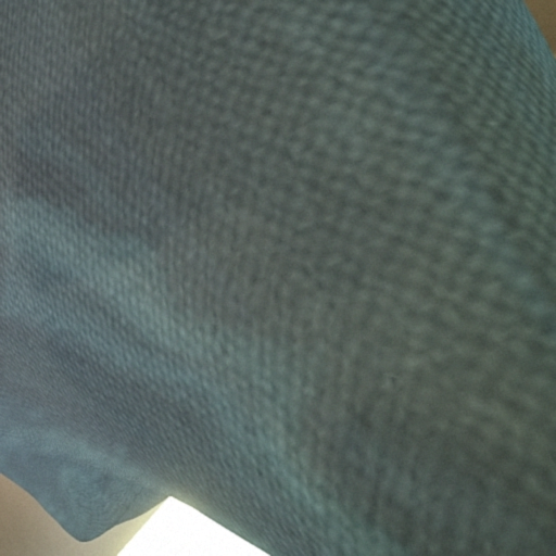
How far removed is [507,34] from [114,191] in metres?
0.045

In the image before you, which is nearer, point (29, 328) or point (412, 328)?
point (412, 328)

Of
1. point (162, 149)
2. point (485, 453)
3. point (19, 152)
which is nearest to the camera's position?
point (485, 453)

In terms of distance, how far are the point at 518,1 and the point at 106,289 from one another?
0.198 ft

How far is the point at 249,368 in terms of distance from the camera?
0.051 m

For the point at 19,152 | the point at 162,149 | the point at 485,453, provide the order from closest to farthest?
the point at 485,453 < the point at 162,149 < the point at 19,152

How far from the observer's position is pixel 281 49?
0.056 meters

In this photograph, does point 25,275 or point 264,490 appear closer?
point 264,490

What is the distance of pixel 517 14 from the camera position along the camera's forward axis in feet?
0.227

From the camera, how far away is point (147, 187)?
0.060m

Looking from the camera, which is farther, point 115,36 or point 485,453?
point 115,36

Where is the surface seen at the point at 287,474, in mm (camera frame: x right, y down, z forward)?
(1, 16, 49)

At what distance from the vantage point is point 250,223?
5.2 cm

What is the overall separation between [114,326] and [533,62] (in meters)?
0.054

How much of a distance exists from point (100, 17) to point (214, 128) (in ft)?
0.081

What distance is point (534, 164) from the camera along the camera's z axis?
0.163 ft

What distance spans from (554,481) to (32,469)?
0.269 meters

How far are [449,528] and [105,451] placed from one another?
7.0 centimetres

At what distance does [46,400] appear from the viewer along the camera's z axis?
3.95 inches

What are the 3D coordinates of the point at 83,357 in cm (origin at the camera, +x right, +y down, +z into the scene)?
(-2.5, 1.0, 7.7)

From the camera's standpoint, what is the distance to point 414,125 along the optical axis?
5.0 centimetres

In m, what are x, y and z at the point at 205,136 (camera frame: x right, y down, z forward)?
(-0.007, -0.013, 0.057)

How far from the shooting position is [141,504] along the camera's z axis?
0.332m
